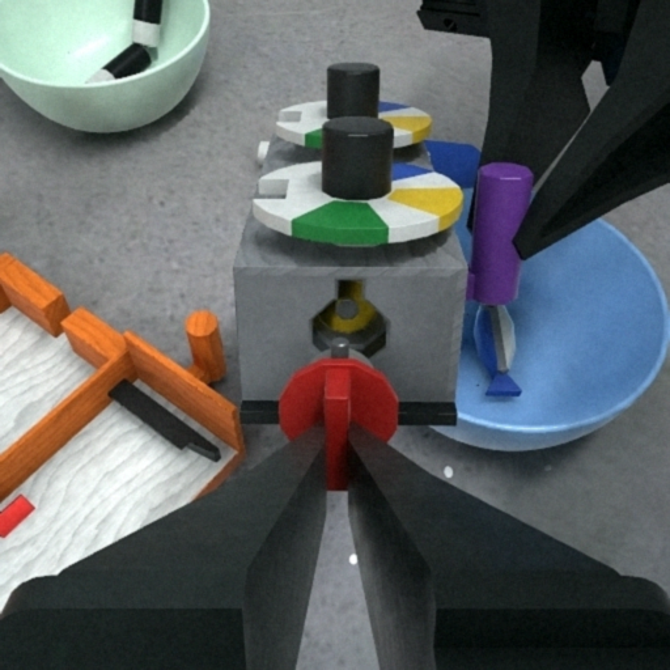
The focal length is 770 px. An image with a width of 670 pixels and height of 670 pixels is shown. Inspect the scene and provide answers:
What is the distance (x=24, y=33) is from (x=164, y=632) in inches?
18.42

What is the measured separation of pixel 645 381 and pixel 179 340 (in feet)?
0.68

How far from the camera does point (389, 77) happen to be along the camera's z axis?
1.613 ft

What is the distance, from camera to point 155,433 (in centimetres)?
32.7

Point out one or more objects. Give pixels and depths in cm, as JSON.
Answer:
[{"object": "sardine", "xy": [500, 336], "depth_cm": 34.8}]

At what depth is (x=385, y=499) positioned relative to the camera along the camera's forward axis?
115mm

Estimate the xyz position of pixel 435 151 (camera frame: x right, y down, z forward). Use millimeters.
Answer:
(56, -103, 430)

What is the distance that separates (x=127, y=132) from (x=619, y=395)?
316 mm

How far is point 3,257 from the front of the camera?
0.36m

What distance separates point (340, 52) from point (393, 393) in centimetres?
39.4

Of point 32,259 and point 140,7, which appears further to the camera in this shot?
point 140,7

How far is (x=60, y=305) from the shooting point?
34.8 cm

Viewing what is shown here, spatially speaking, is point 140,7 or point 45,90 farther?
point 140,7

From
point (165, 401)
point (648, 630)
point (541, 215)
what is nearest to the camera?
point (648, 630)

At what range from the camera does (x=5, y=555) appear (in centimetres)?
29.6

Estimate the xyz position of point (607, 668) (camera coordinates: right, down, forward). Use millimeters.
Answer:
(30, 37, 85)

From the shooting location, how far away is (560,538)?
0.31 m

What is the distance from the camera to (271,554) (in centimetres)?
10.3
